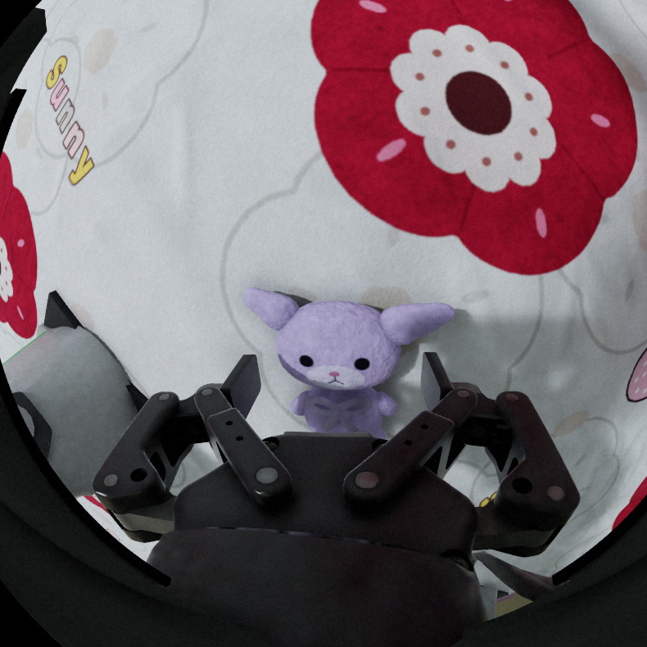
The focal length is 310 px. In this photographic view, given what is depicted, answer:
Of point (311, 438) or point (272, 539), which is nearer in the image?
point (272, 539)

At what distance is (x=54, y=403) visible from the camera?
0.17 meters

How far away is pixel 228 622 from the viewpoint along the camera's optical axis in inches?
0.38

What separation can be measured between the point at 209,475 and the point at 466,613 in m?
0.07

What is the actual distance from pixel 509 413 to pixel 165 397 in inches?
5.17

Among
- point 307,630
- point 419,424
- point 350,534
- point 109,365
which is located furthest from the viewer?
point 109,365

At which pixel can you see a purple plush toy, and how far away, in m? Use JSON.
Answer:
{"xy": [312, 348], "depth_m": 0.157}

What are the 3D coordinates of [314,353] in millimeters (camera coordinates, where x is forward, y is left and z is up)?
(157, 5, -15)

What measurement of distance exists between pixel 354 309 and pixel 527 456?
10.8 cm

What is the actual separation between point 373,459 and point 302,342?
0.09 metres

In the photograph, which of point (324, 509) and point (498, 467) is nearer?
point (324, 509)

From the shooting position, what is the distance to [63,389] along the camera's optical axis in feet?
0.58

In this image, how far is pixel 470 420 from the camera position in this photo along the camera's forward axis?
0.10 meters

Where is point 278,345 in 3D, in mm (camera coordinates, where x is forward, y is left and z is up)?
(169, 25, -12)

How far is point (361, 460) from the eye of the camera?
0.273 ft

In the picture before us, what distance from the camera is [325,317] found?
0.507 ft

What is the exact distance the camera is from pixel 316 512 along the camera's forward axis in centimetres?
6.7

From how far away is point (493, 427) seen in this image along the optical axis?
0.10m
